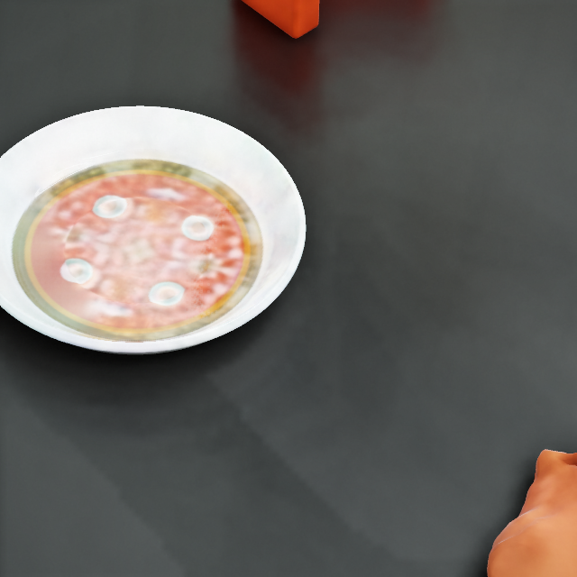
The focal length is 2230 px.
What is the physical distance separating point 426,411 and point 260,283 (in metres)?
0.06

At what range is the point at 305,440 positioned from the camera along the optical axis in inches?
21.41

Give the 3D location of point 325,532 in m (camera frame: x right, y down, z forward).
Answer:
(0.009, 0.057, 0.525)

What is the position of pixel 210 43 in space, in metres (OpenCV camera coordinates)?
(-0.022, -0.070, 0.642)

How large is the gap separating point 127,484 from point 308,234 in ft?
0.31

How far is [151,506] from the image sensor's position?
20.85 inches

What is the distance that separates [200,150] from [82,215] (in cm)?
3.7

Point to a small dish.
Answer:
(152, 233)

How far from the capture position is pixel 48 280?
1.875ft

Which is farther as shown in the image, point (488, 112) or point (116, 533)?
point (488, 112)

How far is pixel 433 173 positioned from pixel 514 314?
0.05m

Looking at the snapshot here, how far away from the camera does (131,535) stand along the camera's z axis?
524 millimetres

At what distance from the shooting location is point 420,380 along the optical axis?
0.56 meters

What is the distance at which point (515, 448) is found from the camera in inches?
21.39

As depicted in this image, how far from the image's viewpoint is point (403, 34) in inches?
25.43

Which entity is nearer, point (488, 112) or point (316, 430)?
point (316, 430)

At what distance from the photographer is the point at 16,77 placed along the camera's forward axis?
2.068 ft
